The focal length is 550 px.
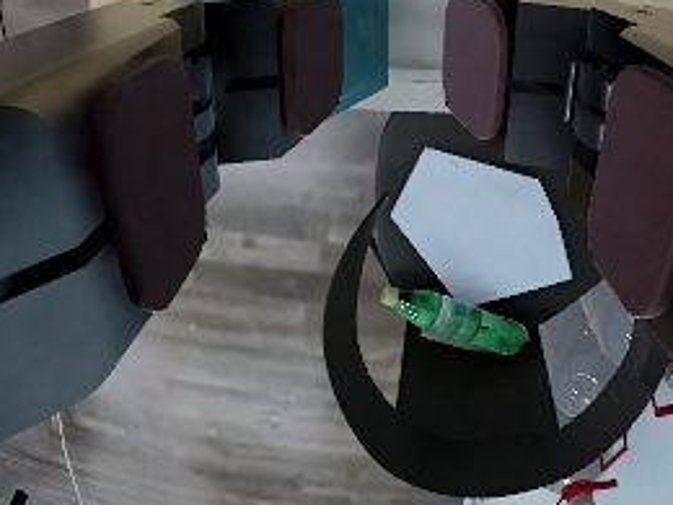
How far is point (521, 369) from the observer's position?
3.107 ft

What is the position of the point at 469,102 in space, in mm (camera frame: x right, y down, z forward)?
(29, -32, 113)

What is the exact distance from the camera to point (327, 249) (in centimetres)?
136.4

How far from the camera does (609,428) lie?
79.4cm

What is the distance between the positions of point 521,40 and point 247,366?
1.62 m

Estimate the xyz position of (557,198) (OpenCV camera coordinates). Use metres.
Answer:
(0.354, -0.081, 0.830)

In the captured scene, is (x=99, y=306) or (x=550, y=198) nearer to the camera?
(x=99, y=306)

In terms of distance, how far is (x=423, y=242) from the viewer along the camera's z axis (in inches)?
34.95

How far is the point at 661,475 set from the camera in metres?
1.16

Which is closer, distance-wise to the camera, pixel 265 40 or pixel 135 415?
pixel 265 40

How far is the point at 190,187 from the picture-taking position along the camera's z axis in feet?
0.24

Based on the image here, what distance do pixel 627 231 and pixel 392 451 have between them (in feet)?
2.65

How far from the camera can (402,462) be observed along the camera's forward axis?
2.653 ft

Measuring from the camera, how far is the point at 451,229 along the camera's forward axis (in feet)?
2.85

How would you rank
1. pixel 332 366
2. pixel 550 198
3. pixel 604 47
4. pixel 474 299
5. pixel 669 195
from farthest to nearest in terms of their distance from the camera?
pixel 474 299, pixel 550 198, pixel 332 366, pixel 604 47, pixel 669 195

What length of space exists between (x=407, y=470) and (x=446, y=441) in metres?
0.11

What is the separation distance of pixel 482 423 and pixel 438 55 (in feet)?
2.38
